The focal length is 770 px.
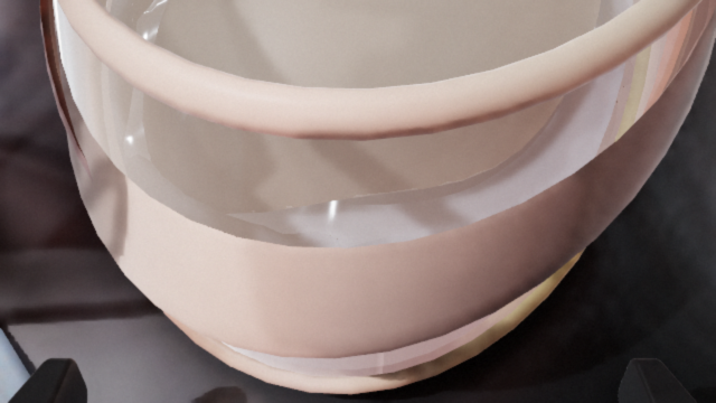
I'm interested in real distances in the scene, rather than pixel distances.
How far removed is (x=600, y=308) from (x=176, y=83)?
9.8 cm

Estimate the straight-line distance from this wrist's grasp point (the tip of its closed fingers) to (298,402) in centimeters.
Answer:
2.5

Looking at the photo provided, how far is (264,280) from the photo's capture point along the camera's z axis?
0.105 metres

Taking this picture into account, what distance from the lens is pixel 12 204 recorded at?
0.161m

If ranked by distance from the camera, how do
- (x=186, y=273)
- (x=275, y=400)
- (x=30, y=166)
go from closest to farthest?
(x=186, y=273), (x=275, y=400), (x=30, y=166)

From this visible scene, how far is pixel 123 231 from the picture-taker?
120 mm

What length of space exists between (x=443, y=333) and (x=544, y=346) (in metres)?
0.044

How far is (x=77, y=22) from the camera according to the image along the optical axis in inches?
3.99

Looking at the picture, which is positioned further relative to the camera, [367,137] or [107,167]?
[107,167]

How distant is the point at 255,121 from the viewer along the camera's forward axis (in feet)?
0.287

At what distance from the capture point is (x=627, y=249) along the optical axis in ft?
0.511

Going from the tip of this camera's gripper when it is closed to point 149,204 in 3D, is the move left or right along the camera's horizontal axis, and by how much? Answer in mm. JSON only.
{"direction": "left", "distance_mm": 29}

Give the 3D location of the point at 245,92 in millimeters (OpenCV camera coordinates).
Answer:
(-13, -12, 87)

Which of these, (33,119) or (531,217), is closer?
(531,217)

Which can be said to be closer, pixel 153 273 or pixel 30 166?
pixel 153 273

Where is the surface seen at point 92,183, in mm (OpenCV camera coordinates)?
(-44, -3, 126)

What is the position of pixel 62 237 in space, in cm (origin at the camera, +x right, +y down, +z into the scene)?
(-6.1, 0.7, 15.7)

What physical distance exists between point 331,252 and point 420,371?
4.4 centimetres

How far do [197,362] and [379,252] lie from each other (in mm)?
62

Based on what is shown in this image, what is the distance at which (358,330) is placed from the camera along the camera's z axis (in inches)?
4.28

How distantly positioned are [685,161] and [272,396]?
3.92 inches

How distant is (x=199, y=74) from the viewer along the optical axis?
0.292ft

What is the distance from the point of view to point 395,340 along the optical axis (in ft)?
0.361

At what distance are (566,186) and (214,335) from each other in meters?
0.056

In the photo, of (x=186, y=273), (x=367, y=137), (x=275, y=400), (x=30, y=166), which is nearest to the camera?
(x=367, y=137)

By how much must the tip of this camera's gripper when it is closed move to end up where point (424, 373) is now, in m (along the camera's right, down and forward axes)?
(0.012, 0.002, 0.013)

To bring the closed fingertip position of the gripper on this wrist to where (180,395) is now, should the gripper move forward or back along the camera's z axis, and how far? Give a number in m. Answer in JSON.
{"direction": "forward", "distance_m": 0.021}
